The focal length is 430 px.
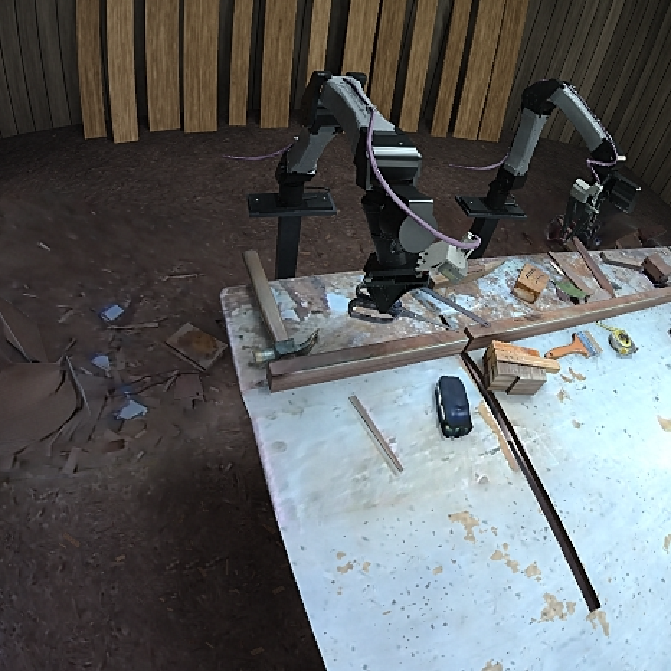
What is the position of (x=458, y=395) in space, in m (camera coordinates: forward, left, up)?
(0.749, -0.221, -0.107)

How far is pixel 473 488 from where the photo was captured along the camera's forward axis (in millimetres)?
656

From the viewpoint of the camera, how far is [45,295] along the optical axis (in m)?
1.688

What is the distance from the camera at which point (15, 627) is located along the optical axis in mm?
873

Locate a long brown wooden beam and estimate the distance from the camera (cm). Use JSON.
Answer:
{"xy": [344, 357], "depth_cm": 73.5}

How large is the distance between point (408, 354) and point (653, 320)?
85.2 centimetres

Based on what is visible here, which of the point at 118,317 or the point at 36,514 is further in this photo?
the point at 118,317

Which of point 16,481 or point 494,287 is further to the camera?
point 16,481

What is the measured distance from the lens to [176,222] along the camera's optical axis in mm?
2180

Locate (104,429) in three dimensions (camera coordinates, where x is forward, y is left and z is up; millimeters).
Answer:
(1366, 825, -338)

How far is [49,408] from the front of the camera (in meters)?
1.234

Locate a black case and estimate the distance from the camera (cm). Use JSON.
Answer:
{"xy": [455, 415], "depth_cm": 71.9}

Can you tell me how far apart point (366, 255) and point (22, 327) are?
1.675 meters

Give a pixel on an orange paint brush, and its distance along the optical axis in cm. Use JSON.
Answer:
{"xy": [583, 347], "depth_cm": 89.0}

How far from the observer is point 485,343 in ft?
2.770

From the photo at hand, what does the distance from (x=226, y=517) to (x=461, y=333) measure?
37.46 inches

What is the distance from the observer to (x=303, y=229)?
2.285 m

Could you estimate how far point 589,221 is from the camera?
2.934 feet

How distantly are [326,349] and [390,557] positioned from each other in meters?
0.391

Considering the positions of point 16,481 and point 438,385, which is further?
point 16,481
